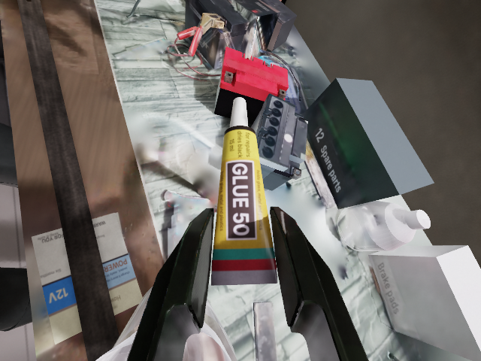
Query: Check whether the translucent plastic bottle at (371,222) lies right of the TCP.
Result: yes
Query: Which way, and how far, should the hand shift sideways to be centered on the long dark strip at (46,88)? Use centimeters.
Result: 28.6 centimeters left
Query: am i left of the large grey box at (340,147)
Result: yes
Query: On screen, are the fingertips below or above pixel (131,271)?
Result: above
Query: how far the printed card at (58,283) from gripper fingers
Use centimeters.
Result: approx. 23.9 centimeters
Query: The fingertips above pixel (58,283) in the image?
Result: yes
